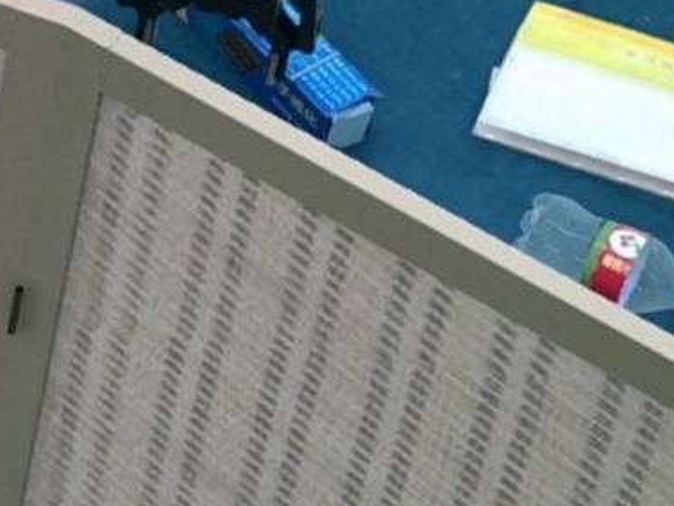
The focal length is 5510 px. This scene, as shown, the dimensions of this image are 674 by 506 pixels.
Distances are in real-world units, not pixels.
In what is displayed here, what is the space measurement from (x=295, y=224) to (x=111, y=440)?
27.5 cm

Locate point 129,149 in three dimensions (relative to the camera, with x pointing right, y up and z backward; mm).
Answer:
(-112, 56, -2966)

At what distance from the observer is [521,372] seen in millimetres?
2909

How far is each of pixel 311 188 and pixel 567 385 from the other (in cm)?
16.9

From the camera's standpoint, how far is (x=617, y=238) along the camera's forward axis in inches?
159.88

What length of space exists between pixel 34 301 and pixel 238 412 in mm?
133

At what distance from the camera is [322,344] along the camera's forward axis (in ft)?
9.795

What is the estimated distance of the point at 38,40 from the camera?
115.45 inches

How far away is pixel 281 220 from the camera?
2.935 m

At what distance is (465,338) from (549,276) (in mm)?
84

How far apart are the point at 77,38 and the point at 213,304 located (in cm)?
18.6

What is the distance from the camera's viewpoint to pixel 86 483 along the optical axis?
3193 mm

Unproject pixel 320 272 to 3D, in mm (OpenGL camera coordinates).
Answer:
(-9, -11, -2946)

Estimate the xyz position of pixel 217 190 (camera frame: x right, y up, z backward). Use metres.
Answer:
(-0.064, 0.034, -2.948)

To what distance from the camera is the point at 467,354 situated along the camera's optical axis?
2923 mm

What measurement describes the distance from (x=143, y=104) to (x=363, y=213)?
13.7 centimetres

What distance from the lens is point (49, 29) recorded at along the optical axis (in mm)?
2923

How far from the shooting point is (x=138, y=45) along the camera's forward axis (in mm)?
2914
